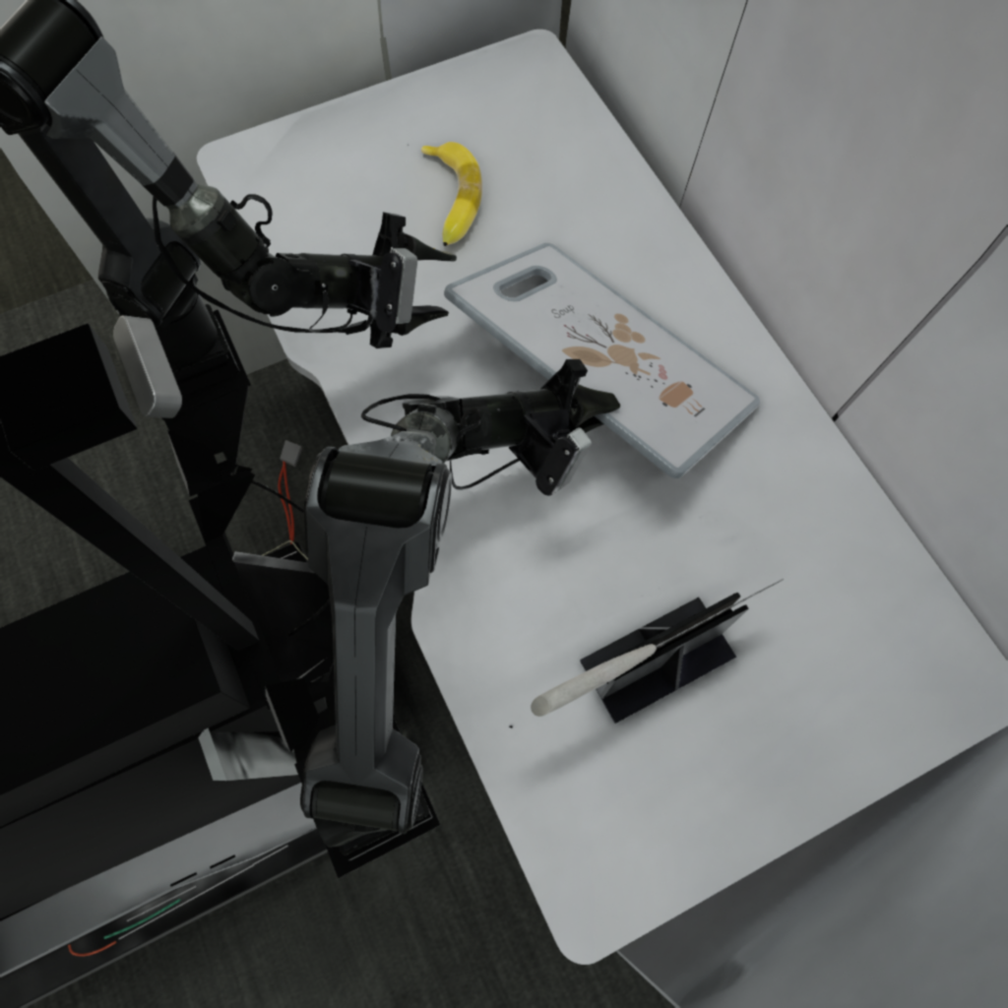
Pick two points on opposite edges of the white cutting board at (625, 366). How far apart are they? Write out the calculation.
True size ≈ 36.6 cm
Edge pixels: (496, 263), (720, 441)
Size in the image = sqrt((720 - 496)^2 + (441 - 263)^2) = 286 px
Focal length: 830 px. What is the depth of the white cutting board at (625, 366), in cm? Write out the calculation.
Distance from the camera = focal length * true size / size in the image = 830 * 36.6 / 286 = 106.2 cm
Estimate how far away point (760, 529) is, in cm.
100.4
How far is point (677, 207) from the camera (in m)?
1.188
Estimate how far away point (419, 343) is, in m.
1.100
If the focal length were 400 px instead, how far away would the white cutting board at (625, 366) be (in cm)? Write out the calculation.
Distance from the camera = focal length * true size / size in the image = 400 * 36.6 / 286 = 51.2 cm
